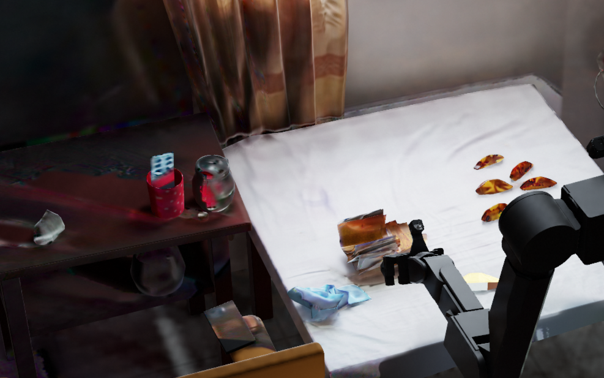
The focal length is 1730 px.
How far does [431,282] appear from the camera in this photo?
3715 millimetres

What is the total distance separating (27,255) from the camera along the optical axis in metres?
4.12

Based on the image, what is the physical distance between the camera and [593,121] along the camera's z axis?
5043mm

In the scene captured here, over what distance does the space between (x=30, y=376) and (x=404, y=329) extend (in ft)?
3.24

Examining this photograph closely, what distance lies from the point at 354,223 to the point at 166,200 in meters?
0.46

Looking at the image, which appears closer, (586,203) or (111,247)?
(586,203)

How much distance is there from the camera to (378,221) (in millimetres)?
4204

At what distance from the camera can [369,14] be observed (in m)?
4.61

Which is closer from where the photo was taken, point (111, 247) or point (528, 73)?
point (111, 247)

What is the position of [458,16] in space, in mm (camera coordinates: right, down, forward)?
(422, -467, 4689)

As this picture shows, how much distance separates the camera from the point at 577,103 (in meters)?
4.99

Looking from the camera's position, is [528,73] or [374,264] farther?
[528,73]

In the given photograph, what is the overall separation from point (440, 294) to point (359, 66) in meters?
1.17

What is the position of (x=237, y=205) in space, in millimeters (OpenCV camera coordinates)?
(-159, 40, 4239)

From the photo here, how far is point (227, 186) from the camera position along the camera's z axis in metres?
4.18

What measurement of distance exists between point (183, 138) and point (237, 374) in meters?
1.30

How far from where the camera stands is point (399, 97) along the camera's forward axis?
4798 millimetres
